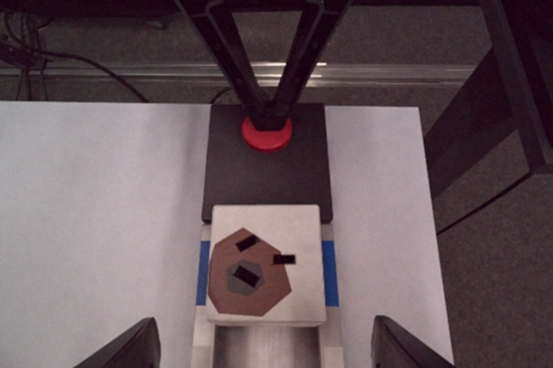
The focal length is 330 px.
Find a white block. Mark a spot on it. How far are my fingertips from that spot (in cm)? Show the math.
Where the fingertips would meet: pixel (261, 336), depth ≈ 9.4 cm
White block: pixel (276, 286), depth ≈ 12.3 cm
Ahead = object depth - fingertip depth = 12.3 - 9.4 = 2.9 cm
Right of the fingertips ≈ 0.5 cm
Down from the fingertips ≈ -0.7 cm
Distance = √(ahead² + right² + down²) = √(2.9² + 0.5² + (-0.7)²) = 3.0 cm
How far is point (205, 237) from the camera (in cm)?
15.9
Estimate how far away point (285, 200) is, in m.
0.160
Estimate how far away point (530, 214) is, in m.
0.806
